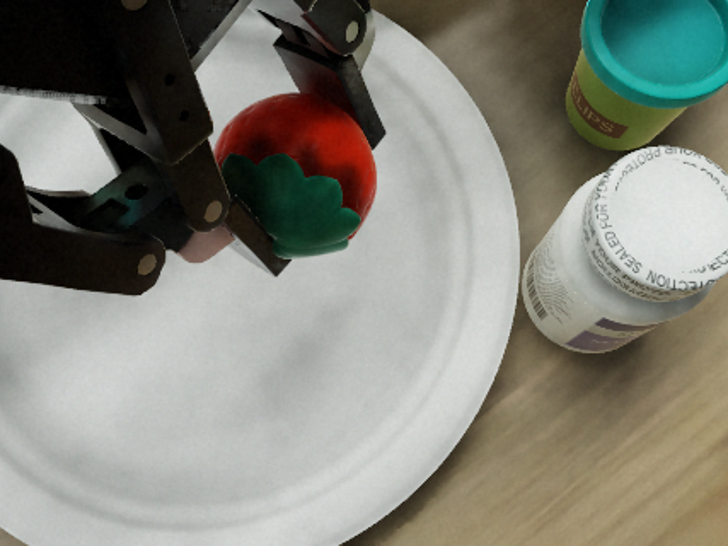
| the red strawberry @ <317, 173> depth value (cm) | 18.9 |
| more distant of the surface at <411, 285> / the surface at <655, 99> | surface at <411, 285> |
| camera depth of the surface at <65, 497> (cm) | 24.6 |
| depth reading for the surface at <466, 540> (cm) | 25.9 |
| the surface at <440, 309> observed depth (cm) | 26.9 |
